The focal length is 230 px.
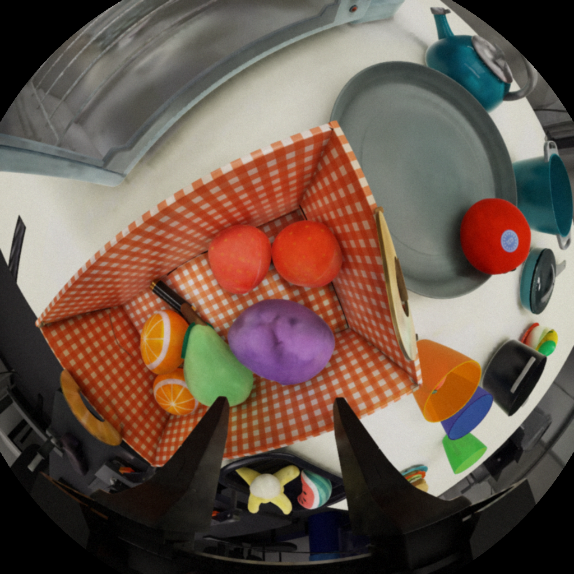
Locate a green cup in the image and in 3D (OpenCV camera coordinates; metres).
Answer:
[469,450], at (0.318, 0.285, 0.232)

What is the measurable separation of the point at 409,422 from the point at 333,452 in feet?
0.422

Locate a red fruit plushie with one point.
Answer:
(240,274)

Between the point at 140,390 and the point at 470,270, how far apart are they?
1.262 feet

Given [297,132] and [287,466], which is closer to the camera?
[297,132]

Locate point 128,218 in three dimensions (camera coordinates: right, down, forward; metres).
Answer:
(-0.163, -0.071, 0.188)

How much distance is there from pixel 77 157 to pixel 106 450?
0.494m

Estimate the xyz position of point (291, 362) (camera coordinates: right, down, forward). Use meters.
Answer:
(0.003, 0.051, 0.146)

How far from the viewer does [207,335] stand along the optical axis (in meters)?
0.166

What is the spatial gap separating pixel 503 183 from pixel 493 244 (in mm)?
124

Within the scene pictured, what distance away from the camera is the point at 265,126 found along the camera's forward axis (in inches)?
6.88

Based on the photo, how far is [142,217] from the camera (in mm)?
97

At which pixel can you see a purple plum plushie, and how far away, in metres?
(285, 351), 0.146 metres

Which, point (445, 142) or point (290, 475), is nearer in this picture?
point (445, 142)

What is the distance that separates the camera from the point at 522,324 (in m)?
0.254

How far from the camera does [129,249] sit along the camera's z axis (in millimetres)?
114

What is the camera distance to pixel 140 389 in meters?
0.185

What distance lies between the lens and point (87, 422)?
105 millimetres

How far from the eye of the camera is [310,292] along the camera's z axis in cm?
20.8

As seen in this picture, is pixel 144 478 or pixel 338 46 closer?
pixel 338 46
